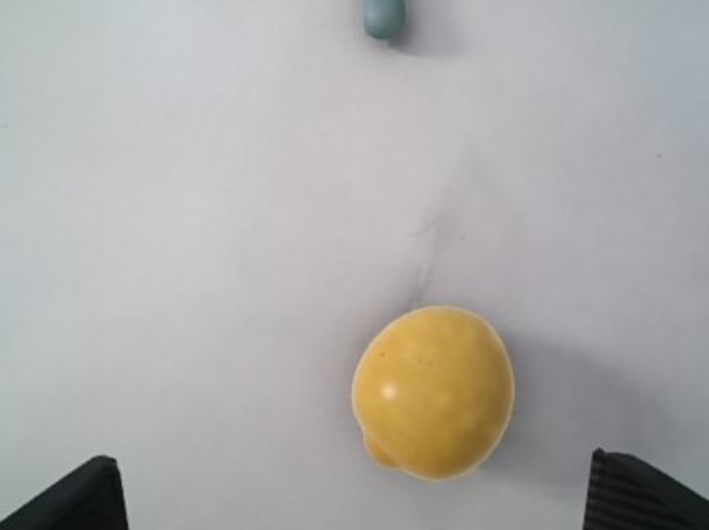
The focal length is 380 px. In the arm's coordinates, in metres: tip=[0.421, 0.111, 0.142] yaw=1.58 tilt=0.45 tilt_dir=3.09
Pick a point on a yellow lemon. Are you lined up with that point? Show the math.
Yellow lemon: at (414, 412)
Spot straight below the gripper: (350, 410)
Error right in the picture ≈ 0.019 m
Error up in the picture ≈ 0.008 m
Picture right, in the arm's axes = (cos(yaw), sin(yaw)) = (cos(1.58), sin(1.58)) = (-0.009, 1.000)
Picture up, in the arm's axes = (-sin(yaw), cos(yaw)) = (-1.000, -0.009)
Move = error right × picture right + error up × picture up = 0.019 × (-0.009, 1.000) + 0.008 × (-1.000, -0.009) = (-0.008, 0.019) m
Target = tip + move = (0.421, 0.111) + (-0.008, 0.019) = (0.413, 0.130) m
Length of the move = √((-0.008)² + 0.019²) = 0.021 m
Lined up (within 0.02 m)? 0.021 ≥ 0.02, so no
